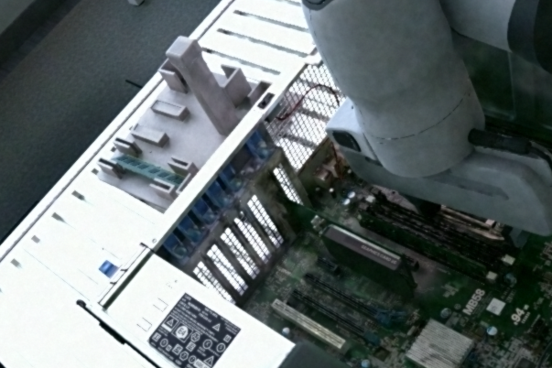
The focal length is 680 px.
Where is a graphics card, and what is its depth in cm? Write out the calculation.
Location: (373, 266)
Edges: (277, 208), (415, 282)
Size in the image = √((415 − 277)² + (282 − 208)²) = 157 px
Real size ≈ 15.0 cm
Distance from the camera = focal length × real size / size in the image = 680 × 15.0 / 157 = 65.0 cm
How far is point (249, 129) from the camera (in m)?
0.606
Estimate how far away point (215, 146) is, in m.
0.853
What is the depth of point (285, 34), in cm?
93.2
